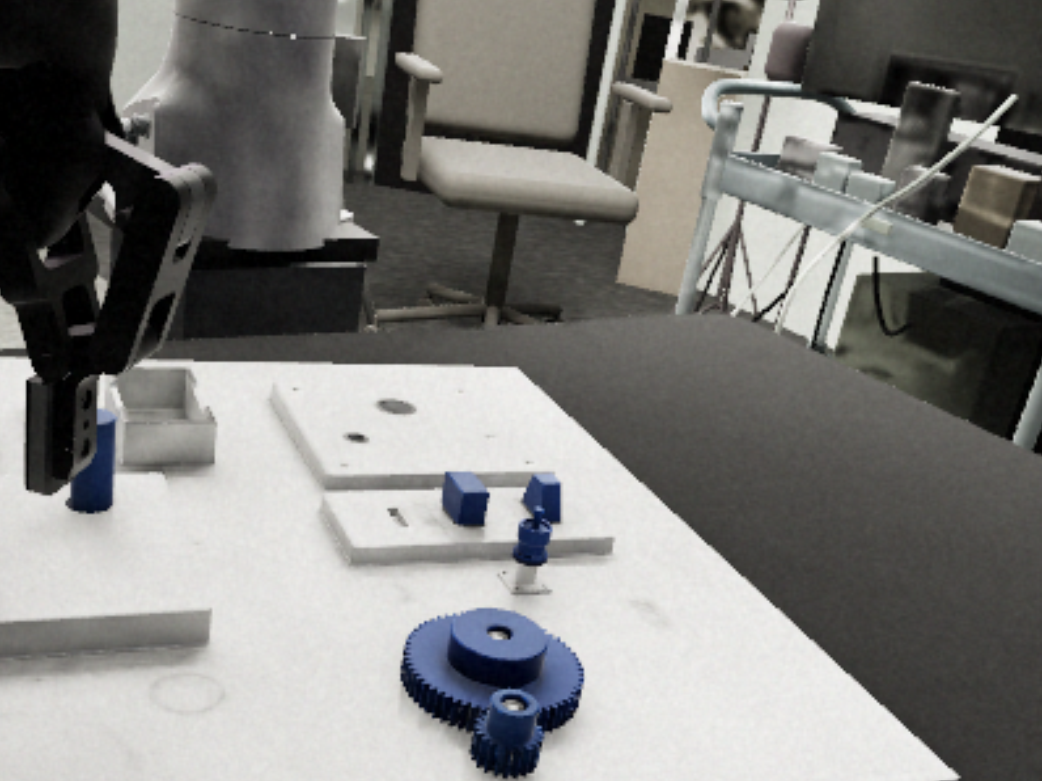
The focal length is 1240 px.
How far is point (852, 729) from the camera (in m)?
0.435
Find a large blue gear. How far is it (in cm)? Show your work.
Pixel: (443, 680)
Opposite edges: (401, 670), (583, 670)
Apparent size = 583 - 401 = 182 px
True size ~ 6.2 cm
Depth = focal length * true size / apparent size = 1240 * 6.2 / 182 = 42.2 cm
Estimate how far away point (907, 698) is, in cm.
47.2
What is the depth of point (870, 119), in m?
1.831
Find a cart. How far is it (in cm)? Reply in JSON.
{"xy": [988, 365], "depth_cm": 160.0}
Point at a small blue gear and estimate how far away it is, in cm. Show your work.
Pixel: (522, 745)
Opposite edges: (501, 772), (517, 689)
Apparent size = sqrt((517 - 501)**2 + (772 - 689)**2) = 85 px
True size ~ 2.6 cm
Depth = focal length * true size / apparent size = 1240 * 2.6 / 85 = 37.9 cm
